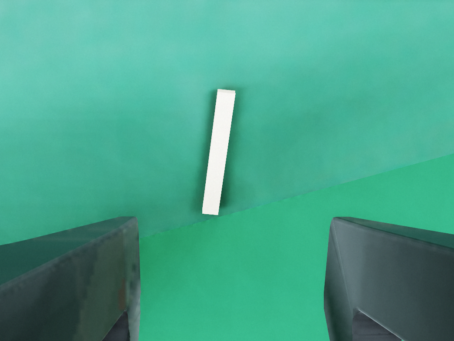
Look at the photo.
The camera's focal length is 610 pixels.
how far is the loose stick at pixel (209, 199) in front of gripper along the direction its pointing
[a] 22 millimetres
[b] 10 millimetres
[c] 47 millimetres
[a]

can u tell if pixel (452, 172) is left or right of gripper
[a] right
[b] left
[a]

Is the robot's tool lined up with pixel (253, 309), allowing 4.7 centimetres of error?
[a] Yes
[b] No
[a]

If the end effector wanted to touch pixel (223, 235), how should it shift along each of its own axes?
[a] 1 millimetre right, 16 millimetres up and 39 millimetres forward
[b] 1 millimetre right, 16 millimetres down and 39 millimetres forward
[b]

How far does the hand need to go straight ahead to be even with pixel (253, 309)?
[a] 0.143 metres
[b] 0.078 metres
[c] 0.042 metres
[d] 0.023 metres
[c]

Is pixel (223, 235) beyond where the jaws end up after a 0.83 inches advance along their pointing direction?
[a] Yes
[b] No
[a]

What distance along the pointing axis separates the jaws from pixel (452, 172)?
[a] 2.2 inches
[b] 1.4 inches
[b]

